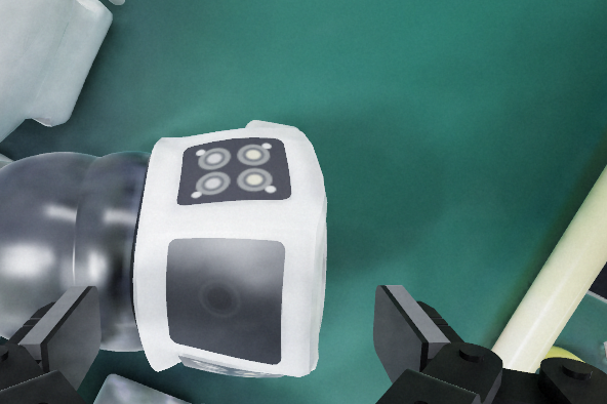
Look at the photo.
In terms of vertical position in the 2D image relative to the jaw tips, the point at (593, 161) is further up.
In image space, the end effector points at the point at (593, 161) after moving up.
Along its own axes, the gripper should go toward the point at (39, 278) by 69 millimetres to the left and 4 millimetres up.
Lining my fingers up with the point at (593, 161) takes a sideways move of 233 millimetres to the right.
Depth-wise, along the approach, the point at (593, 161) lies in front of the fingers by 164 millimetres.
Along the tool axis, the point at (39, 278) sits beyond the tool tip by 14 millimetres.
